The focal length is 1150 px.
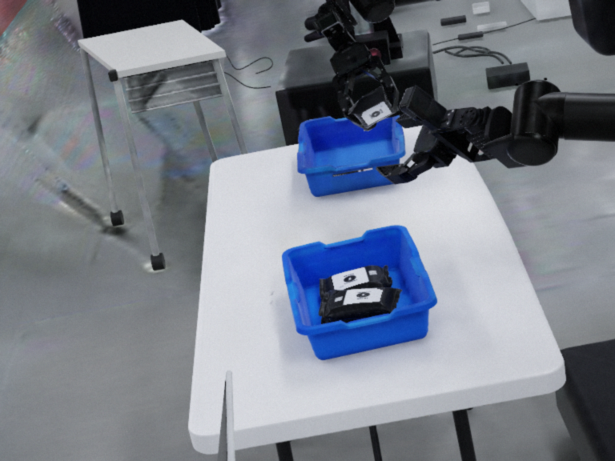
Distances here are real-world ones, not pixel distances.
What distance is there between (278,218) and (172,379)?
43.98 inches

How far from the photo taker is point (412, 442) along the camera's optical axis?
9.618ft

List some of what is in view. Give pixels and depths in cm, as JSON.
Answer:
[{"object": "table", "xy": [188, 57], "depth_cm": 380.3}, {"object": "black packet", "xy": [376, 99], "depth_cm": 224.0}]

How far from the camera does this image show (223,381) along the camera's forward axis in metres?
1.92

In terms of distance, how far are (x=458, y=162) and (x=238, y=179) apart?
20.65 inches

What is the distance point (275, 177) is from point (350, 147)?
8.12 inches

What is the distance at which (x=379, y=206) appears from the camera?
2.44 meters

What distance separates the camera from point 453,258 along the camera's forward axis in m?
2.16

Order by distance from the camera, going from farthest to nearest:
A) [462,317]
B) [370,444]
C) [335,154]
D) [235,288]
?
[370,444] → [335,154] → [235,288] → [462,317]

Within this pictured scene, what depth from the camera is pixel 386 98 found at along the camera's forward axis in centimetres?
226.1

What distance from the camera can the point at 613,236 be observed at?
3.73m

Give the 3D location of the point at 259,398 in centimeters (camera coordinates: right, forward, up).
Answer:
(-7.8, 185.3, -27.1)

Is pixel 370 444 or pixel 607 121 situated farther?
pixel 370 444

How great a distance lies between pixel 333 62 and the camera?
2.34 m

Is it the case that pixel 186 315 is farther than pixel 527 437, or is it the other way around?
pixel 186 315

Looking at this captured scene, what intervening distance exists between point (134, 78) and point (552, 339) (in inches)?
91.49

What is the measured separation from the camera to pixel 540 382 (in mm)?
1771

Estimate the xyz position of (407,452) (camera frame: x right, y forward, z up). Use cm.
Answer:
(25.1, 289.6, -56.0)
